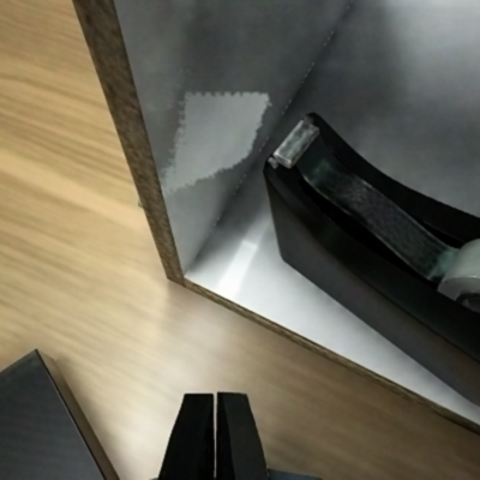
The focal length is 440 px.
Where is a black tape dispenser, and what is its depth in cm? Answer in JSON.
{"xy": [471, 275], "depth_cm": 15.8}
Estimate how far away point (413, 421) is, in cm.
20.7
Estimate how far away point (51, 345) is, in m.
0.23
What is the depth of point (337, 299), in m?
0.21
